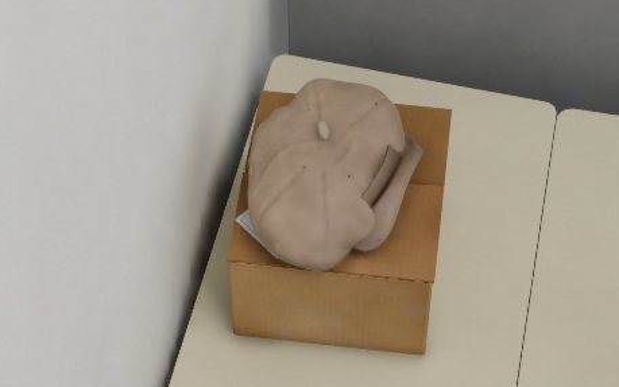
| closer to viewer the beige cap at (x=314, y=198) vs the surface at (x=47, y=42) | The surface at (x=47, y=42). |
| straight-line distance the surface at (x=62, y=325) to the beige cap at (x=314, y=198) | 0.4 meters. |
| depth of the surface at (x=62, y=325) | 1.4 meters. |
